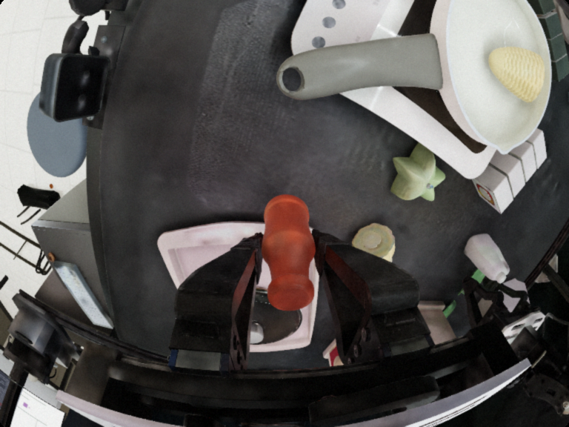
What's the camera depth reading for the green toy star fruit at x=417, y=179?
16.2 cm.
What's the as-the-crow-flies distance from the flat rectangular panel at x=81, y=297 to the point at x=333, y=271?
93.7 cm.
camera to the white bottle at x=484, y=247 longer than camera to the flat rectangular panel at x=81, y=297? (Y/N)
N.
